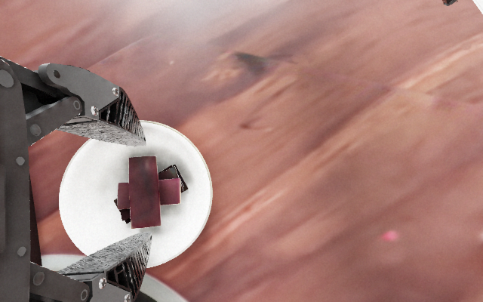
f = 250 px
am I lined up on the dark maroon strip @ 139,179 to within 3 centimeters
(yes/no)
Yes
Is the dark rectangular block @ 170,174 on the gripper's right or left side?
Right
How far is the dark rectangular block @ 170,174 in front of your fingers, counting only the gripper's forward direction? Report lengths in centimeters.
About 2.0 centimeters
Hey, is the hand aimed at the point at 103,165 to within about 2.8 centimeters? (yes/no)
No
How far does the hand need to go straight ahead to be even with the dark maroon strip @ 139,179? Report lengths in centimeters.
About 1.1 centimeters
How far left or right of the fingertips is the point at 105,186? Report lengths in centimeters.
Left: 4.5 centimeters
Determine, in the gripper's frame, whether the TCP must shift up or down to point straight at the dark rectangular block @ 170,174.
Up
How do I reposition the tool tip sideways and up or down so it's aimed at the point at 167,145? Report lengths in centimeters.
Right: 1.0 centimeters, up: 3.5 centimeters
